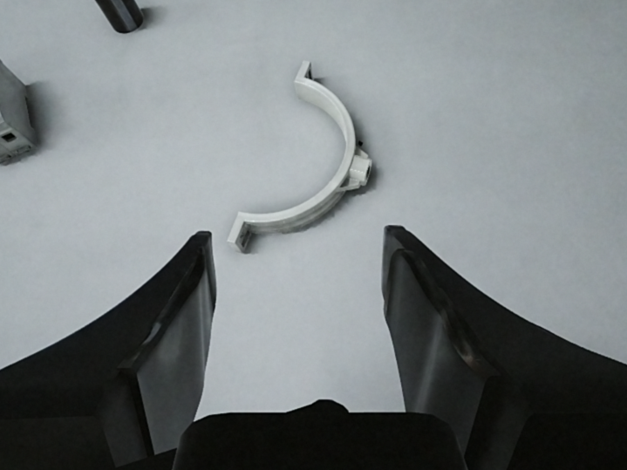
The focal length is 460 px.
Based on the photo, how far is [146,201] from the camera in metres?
0.327

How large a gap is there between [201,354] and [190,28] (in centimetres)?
36.0

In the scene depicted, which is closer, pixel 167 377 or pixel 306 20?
pixel 167 377

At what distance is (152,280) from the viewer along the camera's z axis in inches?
3.76

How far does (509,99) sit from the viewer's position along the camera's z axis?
1.065 ft

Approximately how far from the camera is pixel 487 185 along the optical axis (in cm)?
30.2

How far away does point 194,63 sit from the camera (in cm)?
37.2

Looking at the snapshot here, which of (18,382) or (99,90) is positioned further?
(99,90)

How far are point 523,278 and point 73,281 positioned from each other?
0.290 meters

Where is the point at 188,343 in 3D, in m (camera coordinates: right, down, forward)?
(-0.025, 0.022, 0.094)

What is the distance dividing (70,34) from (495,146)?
1.245 ft

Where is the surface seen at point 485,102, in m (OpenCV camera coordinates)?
(0.125, -0.097, 0.326)

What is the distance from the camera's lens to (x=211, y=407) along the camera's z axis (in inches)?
10.67

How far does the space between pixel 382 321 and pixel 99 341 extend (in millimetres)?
221

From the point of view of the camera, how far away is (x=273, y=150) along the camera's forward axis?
331 mm

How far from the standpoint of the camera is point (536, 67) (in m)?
0.332

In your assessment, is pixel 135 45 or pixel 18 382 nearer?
pixel 18 382

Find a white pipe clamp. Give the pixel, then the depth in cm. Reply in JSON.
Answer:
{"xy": [296, 218], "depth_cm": 29.7}
